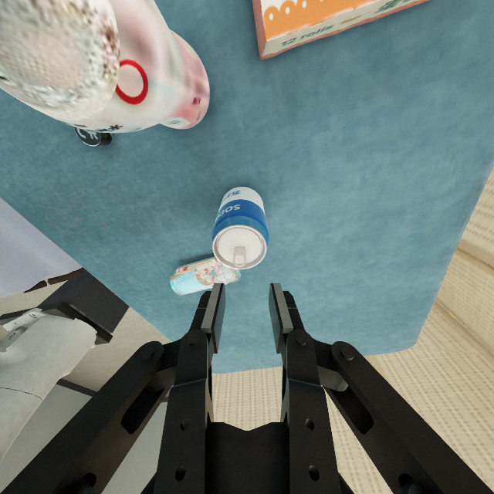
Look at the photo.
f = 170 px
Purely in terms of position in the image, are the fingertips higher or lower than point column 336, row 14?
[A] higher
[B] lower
[B]
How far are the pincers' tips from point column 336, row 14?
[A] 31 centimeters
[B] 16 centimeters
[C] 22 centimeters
[C]
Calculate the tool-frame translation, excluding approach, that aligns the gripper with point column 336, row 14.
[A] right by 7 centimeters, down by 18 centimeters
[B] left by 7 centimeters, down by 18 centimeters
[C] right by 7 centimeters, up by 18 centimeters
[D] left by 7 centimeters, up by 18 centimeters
[C]
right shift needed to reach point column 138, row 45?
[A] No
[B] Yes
[A]
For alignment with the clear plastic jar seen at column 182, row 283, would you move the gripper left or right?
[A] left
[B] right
[A]
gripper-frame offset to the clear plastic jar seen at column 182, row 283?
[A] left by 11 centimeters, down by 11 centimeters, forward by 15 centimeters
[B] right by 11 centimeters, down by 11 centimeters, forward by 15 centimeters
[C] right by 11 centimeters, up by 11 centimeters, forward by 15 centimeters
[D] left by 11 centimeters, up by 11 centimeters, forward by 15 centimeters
[A]
